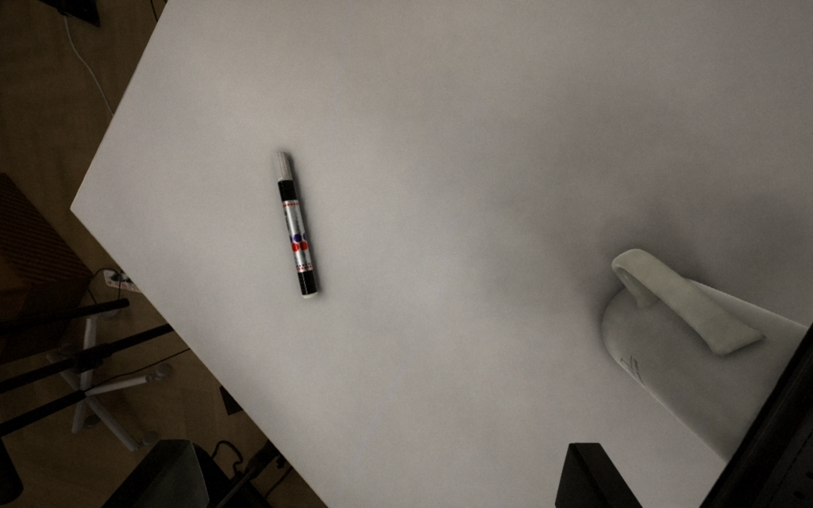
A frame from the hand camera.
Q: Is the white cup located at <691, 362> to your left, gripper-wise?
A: No.
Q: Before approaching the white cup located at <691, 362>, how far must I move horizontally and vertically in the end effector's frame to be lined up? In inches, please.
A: Right: 5.9 inches, down: 1.1 inches.
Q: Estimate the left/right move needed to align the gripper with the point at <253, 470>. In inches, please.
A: Left: 7.7 inches.
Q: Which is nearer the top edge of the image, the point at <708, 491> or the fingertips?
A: The fingertips.
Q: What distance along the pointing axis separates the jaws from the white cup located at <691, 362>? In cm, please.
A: Approx. 5.8 centimeters.
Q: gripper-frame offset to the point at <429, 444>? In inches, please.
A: Right: 1.1 inches, down: 8.0 inches, forward: 6.1 inches.
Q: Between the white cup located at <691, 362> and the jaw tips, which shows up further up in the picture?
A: The white cup located at <691, 362>.
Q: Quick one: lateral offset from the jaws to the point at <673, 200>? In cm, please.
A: Right: 20.4 centimeters.
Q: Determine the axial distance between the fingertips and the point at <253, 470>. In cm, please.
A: Approx. 21.2 centimeters.
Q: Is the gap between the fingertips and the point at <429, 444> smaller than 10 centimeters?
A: No.
